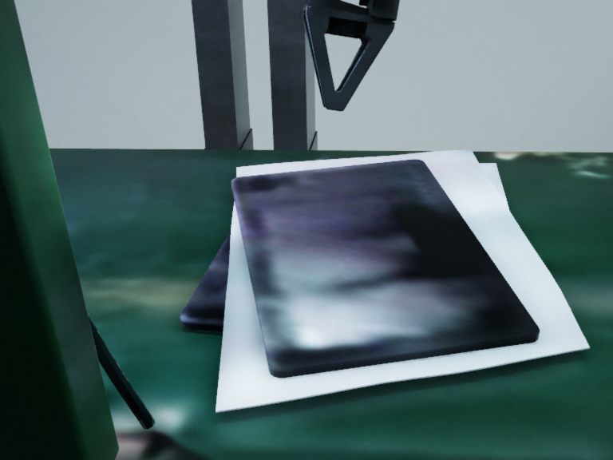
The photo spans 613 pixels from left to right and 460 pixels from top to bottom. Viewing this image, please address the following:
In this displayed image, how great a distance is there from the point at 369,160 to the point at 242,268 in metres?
0.183

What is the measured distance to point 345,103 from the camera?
0.594 m

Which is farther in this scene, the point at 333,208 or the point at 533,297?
the point at 333,208

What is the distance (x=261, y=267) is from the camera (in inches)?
19.01

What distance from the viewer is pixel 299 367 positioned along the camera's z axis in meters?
0.399

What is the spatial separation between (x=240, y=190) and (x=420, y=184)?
0.453 ft

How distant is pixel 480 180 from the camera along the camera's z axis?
58.9 cm

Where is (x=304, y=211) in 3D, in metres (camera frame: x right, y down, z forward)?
(-0.001, -0.014, 0.544)

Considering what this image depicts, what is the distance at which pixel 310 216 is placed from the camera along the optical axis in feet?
1.761

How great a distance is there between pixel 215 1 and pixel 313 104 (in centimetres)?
19.4

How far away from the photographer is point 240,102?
1000mm

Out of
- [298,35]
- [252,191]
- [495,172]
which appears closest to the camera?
[252,191]

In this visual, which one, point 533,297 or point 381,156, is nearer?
point 533,297

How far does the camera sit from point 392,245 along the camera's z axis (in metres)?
0.500

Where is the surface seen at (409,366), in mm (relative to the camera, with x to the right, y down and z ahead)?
(56, 74, 406)

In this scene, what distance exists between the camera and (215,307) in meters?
0.459

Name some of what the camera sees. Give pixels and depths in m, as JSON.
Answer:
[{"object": "thin dark rod", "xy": [118, 379], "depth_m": 0.364}, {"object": "black panel", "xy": [325, 230], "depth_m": 0.520}]

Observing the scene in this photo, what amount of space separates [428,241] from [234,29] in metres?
0.539
